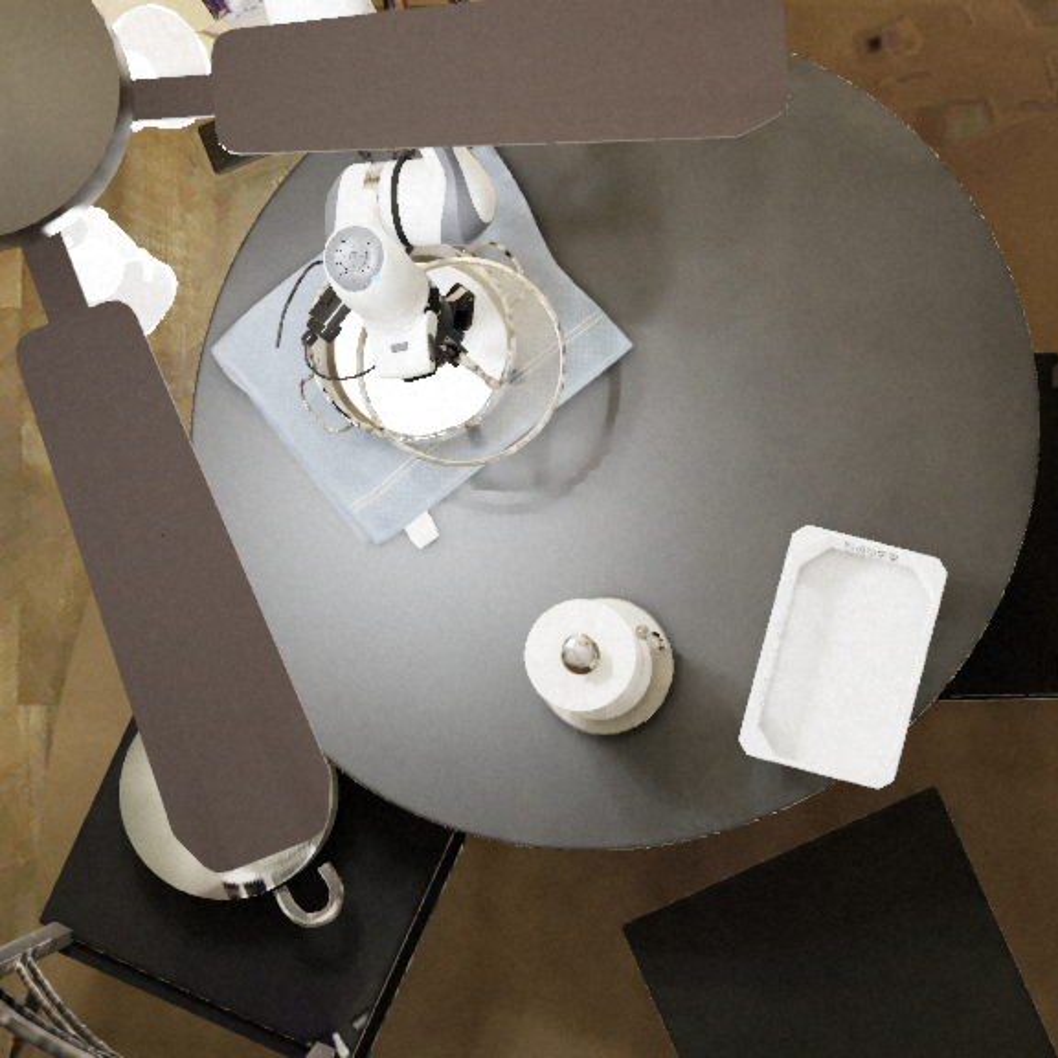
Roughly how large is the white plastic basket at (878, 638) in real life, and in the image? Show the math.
Actual size ~ 29.6 cm
Opposite edges: (813, 771), (873, 542)
Size in pixels = sqrt((873 - 813)**2 + (771 - 542)**2) = 237 px
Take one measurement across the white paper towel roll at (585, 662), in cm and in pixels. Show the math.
Actual size ~ 13.1 cm
Opposite edges: (547, 701), (628, 620)
Size in pixels = sqrt((628 - 547)**2 + (701 - 620)**2) = 115 px
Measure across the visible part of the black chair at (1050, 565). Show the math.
Actual size ~ 45.8 cm
Opposite edges: (1050, 352), (1050, 699)
Size in pixels = 699 - 352 = 347 px
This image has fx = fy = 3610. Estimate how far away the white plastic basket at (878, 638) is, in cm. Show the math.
Depth = focal length * actual size / size in pixels = 3610 * 29.6 / 237 = 450.9 cm
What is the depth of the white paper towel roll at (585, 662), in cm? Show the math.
Depth = focal length * actual size / size in pixels = 3610 * 13.1 / 115 = 411.2 cm
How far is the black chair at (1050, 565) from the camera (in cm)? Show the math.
Depth = focal length * actual size / size in pixels = 3610 * 45.8 / 347 = 476.5 cm
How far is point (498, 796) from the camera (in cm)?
443.4
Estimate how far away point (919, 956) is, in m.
4.69
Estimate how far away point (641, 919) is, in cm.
471.0
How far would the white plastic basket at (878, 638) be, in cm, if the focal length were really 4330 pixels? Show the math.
Depth = focal length * actual size / size in pixels = 4330 * 29.6 / 237 = 540.8 cm
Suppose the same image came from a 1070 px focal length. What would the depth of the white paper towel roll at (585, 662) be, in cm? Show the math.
Depth = focal length * actual size / size in pixels = 1070 * 13.1 / 115 = 121.9 cm
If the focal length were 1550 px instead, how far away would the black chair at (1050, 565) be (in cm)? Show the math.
Depth = focal length * actual size / size in pixels = 1550 * 45.8 / 347 = 204.6 cm
